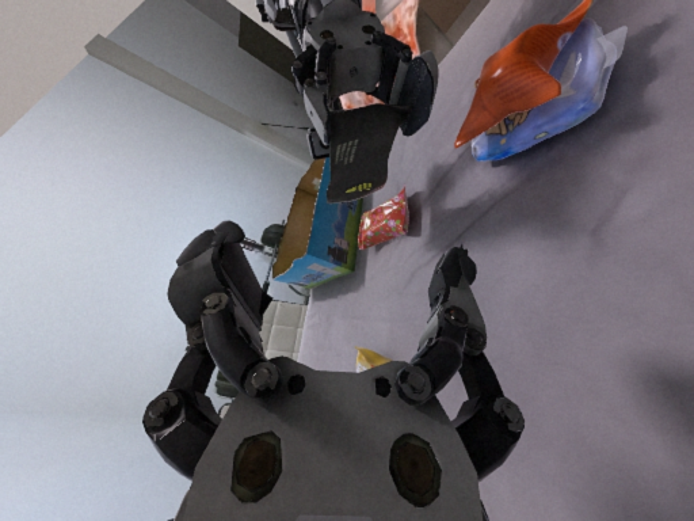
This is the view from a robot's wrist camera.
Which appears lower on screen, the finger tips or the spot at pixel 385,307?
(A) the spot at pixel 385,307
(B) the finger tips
A
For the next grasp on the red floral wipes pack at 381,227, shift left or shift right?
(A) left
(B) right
B
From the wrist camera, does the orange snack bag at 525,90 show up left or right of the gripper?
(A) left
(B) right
B
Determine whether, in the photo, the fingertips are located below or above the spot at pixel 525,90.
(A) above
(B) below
B
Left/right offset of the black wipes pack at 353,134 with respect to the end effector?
0.004 meters right
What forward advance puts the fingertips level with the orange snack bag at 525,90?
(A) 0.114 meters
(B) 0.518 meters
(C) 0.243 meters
A
